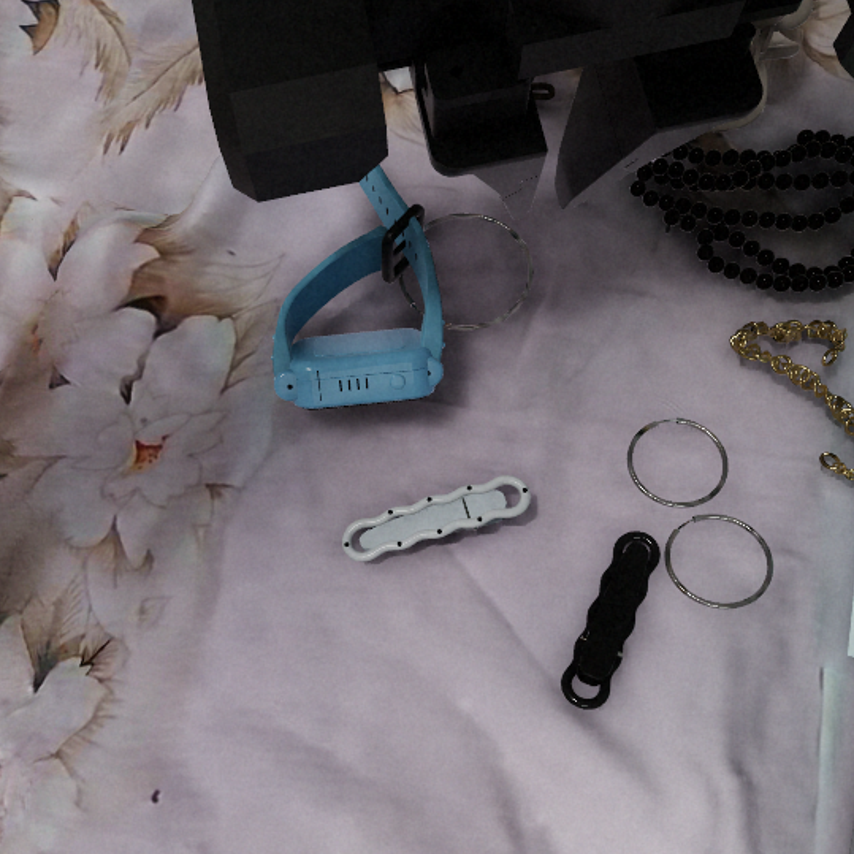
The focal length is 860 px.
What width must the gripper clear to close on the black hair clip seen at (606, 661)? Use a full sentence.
Measured across, the black hair clip seen at (606, 661) comes to 1.5 centimeters.
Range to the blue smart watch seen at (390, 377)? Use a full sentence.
From the viewpoint of this photo, the blue smart watch seen at (390, 377) is 27.3 centimeters away.
